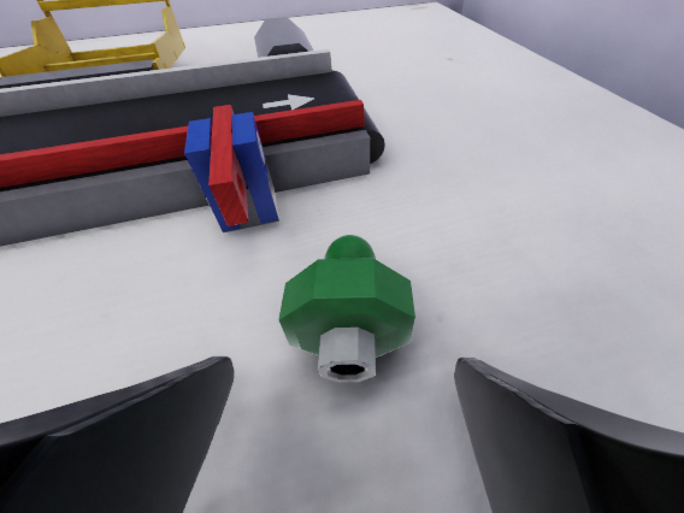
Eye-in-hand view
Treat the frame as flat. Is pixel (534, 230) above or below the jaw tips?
In the frame, pixel (534, 230) is above the jaw tips.

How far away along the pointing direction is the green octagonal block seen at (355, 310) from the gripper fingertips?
In the gripper's forward direction, the gap from the tips to the green octagonal block seen at (355, 310) measures 6 millimetres.

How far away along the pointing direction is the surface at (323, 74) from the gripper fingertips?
In the gripper's forward direction, the gap from the tips to the surface at (323, 74) measures 242 millimetres.

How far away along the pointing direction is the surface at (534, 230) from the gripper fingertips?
In the gripper's forward direction, the gap from the tips to the surface at (534, 230) measures 92 millimetres.

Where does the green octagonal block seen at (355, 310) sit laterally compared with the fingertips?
The side-to-side move that centers the gripper on the green octagonal block seen at (355, 310) is 4 millimetres right.

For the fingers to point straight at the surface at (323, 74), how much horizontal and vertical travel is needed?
Aligning the claw with the surface at (323, 74) in the gripper's own frame takes 29 millimetres left and 61 millimetres up.

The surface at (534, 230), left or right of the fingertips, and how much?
Laterally, the surface at (534, 230) lies away from the gripper tips by 109 millimetres right.

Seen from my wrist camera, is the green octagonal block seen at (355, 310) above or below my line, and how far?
Looking through the wrist camera, the vertical separation between the gripper's forward line and the green octagonal block seen at (355, 310) is 14 millimetres up.

